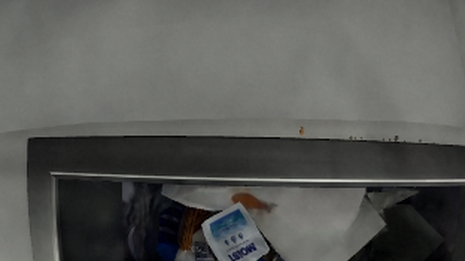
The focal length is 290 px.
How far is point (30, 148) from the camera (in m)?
0.11
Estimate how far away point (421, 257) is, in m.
0.26
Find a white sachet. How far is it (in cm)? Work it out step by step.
Pixel: (219, 231)
Endpoints: (213, 251), (256, 226)
Apparent size = sqrt((256 - 213)**2 + (251 - 226)**2) = 50 px
Physical size ~ 4.6 cm
Depth = focal length * physical size / apparent size = 290 * 4.6 / 50 = 26.7 cm
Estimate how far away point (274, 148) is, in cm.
11.1
